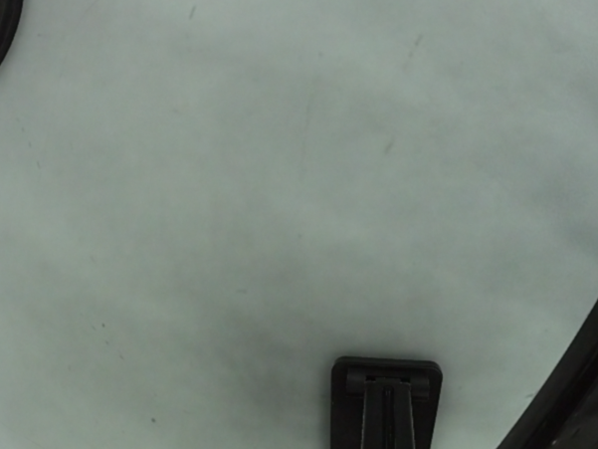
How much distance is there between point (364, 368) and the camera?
23.2 centimetres

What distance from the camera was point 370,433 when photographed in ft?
0.580

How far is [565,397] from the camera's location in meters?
0.232

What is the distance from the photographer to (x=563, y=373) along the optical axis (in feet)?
0.767

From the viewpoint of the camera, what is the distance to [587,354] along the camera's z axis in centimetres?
22.8

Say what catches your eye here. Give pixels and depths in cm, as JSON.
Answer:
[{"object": "black phone stand", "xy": [385, 410], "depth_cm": 19.6}]

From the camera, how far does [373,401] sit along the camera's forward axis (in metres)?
0.201
